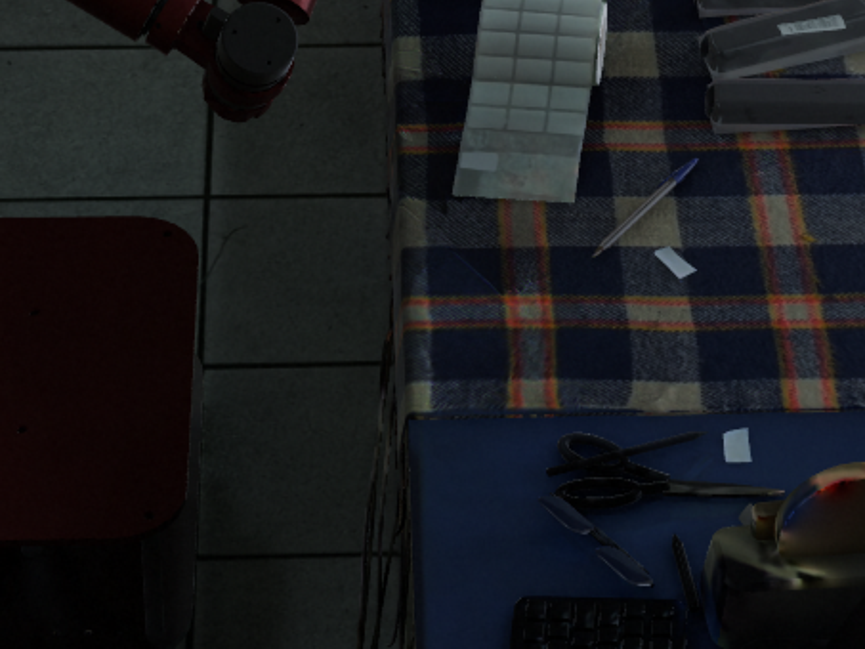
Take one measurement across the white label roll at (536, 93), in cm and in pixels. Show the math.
Real size ≈ 10.9 cm
Endpoints: (472, 84), (590, 102)
Apparent size = √((590 − 472)² + (102 − 84)²) = 119 px
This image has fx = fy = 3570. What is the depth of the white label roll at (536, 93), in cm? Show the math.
Depth = focal length × real size / apparent size = 3570 × 10.9 / 119 = 327.0 cm
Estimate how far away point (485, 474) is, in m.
2.88
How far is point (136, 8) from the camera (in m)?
3.04
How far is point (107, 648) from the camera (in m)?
3.85
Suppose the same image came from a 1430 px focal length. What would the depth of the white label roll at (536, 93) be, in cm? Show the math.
Depth = focal length × real size / apparent size = 1430 × 10.9 / 119 = 131.0 cm
